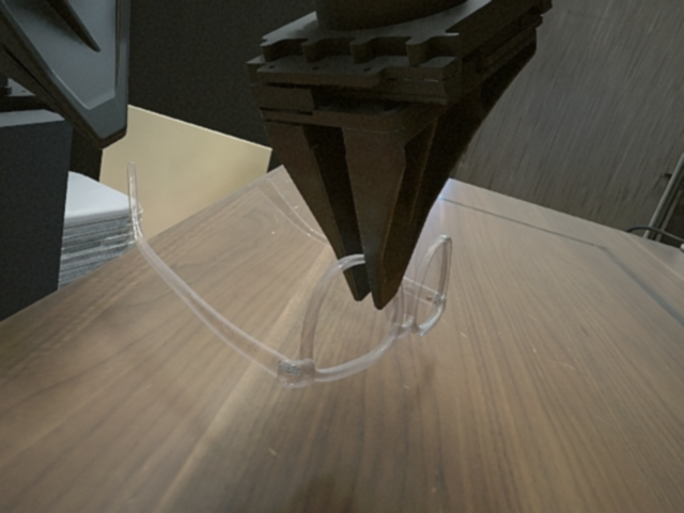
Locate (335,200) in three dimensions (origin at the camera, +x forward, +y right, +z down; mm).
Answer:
(192, -3, -21)

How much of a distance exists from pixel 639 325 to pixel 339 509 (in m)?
0.40

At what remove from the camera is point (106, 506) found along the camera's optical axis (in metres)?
0.17

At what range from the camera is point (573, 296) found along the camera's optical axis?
1.658 feet

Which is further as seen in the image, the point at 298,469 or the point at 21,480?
the point at 298,469

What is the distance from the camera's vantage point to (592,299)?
0.51m

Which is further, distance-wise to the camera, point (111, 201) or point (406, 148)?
point (111, 201)

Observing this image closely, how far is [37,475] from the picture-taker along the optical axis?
6.67 inches

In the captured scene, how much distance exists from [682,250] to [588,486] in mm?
844

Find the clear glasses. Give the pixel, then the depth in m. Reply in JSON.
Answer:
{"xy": [337, 348], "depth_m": 0.199}

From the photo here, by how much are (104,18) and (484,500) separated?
0.792ft

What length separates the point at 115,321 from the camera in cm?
26.0

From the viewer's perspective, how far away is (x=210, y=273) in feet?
1.11

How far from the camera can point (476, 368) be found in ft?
1.04

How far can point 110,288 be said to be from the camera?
288 millimetres

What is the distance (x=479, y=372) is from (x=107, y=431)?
20.7 cm

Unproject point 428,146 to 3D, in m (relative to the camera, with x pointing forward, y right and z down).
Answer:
(0.176, 0.029, -0.037)

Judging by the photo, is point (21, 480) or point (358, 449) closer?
point (21, 480)
